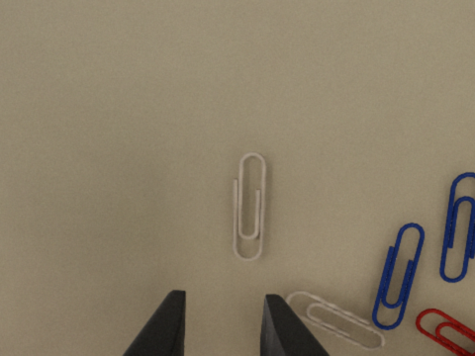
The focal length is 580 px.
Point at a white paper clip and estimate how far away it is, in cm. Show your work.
Pixel: (237, 200)
Opposite edges: (247, 262), (250, 151)
Size in pixels = sqrt((250 - 247)**2 + (262 - 151)**2) = 111 px
Real size ~ 2.7 cm
Depth = focal length * real size / size in pixels = 580 * 2.7 / 111 = 14.1 cm
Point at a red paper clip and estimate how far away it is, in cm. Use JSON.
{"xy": [456, 324], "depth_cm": 13.9}
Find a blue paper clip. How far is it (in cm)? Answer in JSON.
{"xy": [473, 219], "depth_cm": 13.1}
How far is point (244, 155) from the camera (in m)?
0.130
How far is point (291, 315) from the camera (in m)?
0.102
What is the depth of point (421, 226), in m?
0.133
